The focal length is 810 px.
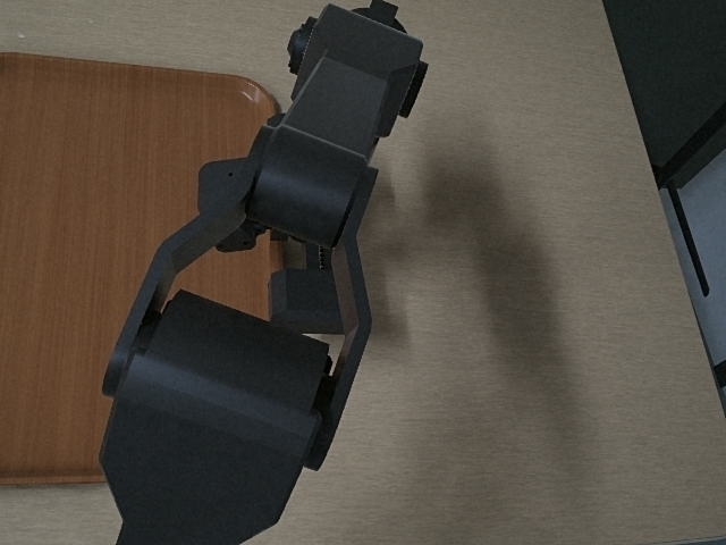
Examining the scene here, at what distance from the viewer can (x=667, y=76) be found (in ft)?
4.42

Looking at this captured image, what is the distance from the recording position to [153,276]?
28.9 cm

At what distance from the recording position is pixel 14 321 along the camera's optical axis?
2.033ft

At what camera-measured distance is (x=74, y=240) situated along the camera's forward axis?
2.181ft

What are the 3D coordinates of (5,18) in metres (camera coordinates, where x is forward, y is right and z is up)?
(0.759, -0.335, 0.237)

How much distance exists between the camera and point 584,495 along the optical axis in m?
0.68

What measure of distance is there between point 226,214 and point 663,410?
560 mm

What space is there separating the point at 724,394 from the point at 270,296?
1386 millimetres

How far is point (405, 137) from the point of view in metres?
0.81

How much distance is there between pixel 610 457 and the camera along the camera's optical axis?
69.8 cm

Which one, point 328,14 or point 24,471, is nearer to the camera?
point 328,14

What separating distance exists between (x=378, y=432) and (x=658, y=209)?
1.339ft

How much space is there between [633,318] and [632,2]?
0.59 meters

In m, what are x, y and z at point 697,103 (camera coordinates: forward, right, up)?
(1.439, 0.593, 0.299)

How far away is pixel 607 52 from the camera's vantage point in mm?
955

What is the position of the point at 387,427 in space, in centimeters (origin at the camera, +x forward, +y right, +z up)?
(66.0, 2.0, -12.6)

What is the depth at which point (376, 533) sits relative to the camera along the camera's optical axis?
616 mm

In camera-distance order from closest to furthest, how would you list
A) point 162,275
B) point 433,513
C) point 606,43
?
point 162,275 → point 433,513 → point 606,43

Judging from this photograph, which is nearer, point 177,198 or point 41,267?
point 41,267

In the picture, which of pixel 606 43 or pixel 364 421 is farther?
pixel 606 43

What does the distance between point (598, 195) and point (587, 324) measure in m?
0.16

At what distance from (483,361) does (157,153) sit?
34.4cm

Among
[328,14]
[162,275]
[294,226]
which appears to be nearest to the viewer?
[162,275]
